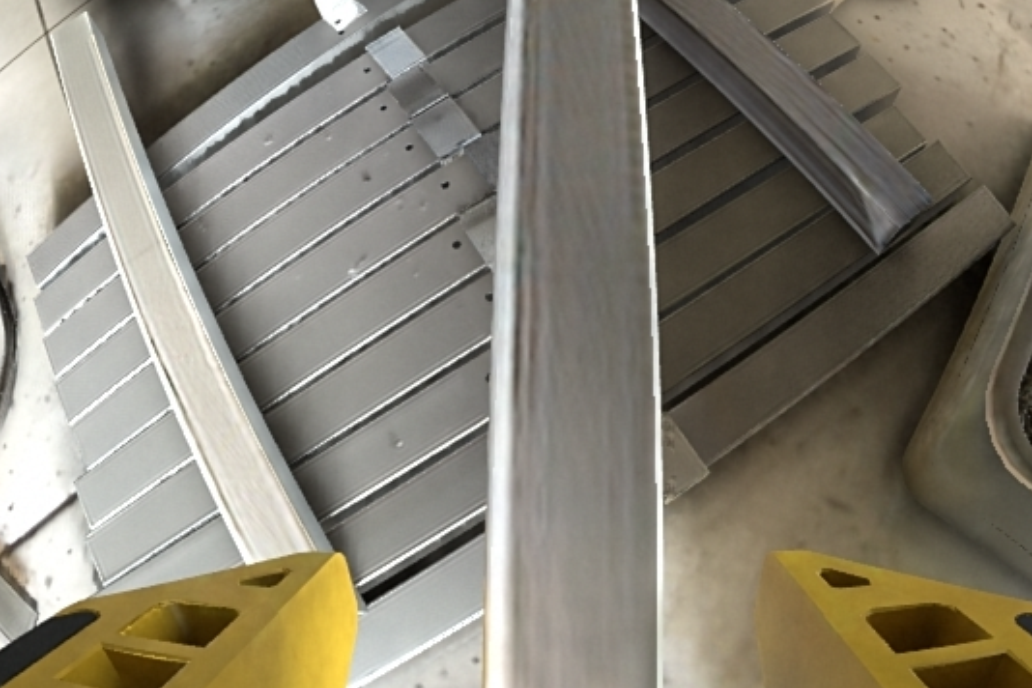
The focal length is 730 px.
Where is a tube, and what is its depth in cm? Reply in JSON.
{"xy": [561, 636], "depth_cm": 9.0}
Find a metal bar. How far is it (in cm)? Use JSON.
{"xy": [802, 259], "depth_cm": 26.4}
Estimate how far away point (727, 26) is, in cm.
27.3
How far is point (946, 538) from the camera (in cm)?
24.9
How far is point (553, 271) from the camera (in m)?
0.105
